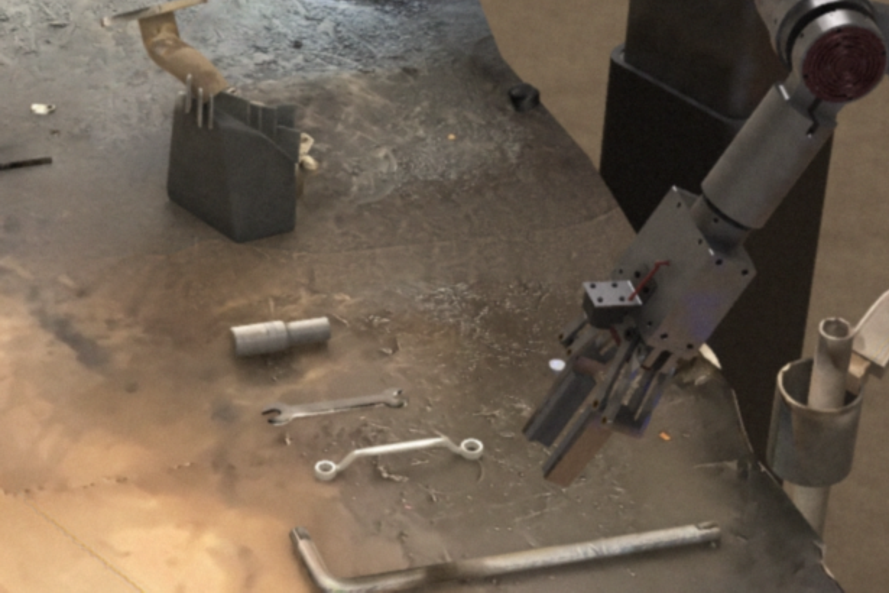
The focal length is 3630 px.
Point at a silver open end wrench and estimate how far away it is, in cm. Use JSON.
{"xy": [385, 398], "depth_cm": 272.9}
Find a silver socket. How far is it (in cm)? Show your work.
Location: (275, 336)
Edges: (229, 343), (330, 328)
Size in the image = sqrt((330 - 229)**2 + (343 - 328)**2) = 102 px
Physical size ~ 7.8 cm
Depth = focal length * physical size / size in the image = 3630 * 7.8 / 102 = 277.6 cm
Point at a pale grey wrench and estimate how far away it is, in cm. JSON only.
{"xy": [323, 466], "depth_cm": 265.9}
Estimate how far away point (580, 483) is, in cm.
267.0
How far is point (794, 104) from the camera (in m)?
2.407
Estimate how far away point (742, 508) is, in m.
2.654
